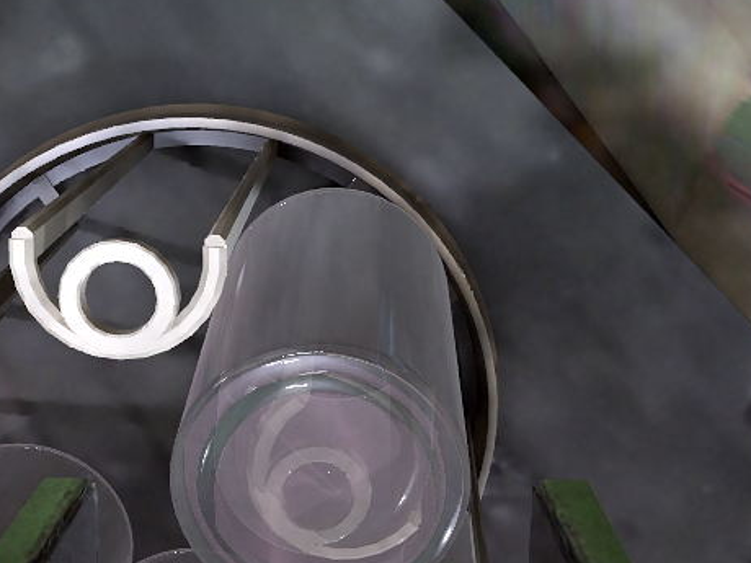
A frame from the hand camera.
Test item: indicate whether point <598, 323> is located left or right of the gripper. Right
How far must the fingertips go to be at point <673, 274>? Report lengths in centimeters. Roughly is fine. Around 21 centimeters
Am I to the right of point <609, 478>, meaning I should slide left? No
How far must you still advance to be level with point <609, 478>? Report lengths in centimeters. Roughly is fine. Around 16 centimeters
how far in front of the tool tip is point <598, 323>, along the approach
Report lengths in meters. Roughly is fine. Around 0.16 meters
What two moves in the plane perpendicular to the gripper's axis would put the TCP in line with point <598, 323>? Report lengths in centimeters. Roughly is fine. Right by 10 centimeters, down by 2 centimeters
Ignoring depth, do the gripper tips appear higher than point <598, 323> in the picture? No
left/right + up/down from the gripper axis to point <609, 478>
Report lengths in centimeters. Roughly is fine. Right by 11 centimeters, down by 8 centimeters
